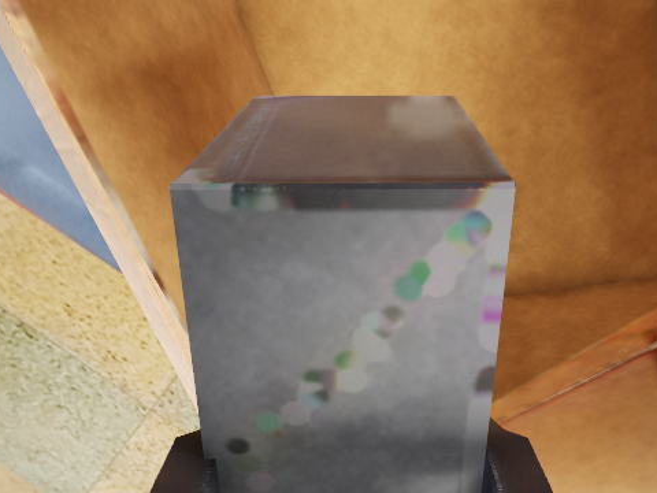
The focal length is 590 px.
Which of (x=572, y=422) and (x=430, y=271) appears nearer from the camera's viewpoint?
(x=430, y=271)

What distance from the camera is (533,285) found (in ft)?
1.889

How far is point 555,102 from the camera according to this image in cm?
49.5

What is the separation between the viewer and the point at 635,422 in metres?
0.395

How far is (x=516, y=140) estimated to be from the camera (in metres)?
0.517

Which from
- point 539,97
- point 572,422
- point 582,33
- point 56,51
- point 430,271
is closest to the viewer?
point 430,271

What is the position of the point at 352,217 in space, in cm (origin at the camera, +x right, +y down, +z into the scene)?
(0.5, -0.6, 12.1)

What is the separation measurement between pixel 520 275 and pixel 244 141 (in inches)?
18.78

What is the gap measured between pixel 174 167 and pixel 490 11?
11.26 inches

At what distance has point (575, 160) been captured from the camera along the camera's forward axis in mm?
512

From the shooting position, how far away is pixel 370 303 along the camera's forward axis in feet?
0.424

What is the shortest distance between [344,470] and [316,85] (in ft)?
1.452

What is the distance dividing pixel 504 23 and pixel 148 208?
0.322 m

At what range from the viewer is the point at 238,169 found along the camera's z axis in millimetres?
129

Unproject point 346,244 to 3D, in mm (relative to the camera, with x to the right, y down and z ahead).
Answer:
(4, 0, 123)

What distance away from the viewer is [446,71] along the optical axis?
1.664 feet

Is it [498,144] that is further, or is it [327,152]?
[498,144]

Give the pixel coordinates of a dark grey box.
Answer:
(349, 321)
